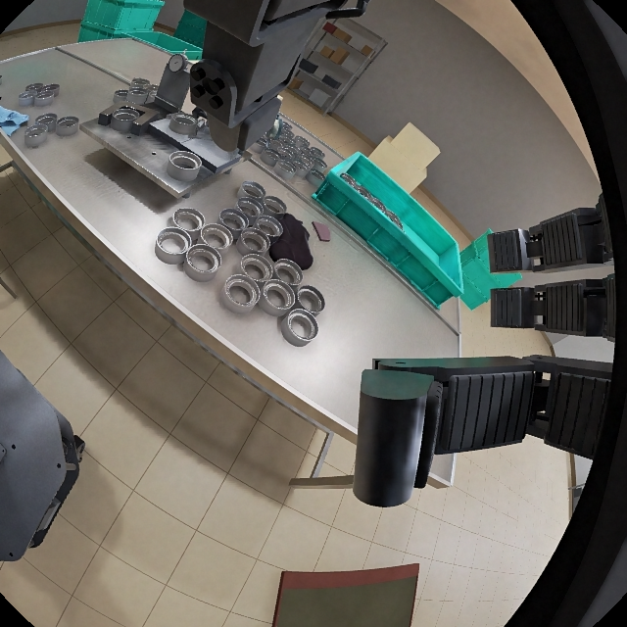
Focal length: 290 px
depth from camera for the green plastic crate at 443,274
Use centimetres. Number only.
88.1
I'd like to know how much farther the spot at pixel 87,400 is than the silver ring at 196,250 from where the camera is. Use centimetres. Number only.
33.9
Looking at this photo, what's the depth of the spot at pixel 363,564? Use centimetres. Number only.
107.5
What distance separates the metal ring at 126,126 from the camera? Use centimetres. Number only.
47.3
Need depth of the spot at pixel 153,187 from the camera. Use centimetres. Number only.
56.2
How far into the scene is the spot at pixel 131,203, counting from the camera? Use centimetres. Number only.
51.0
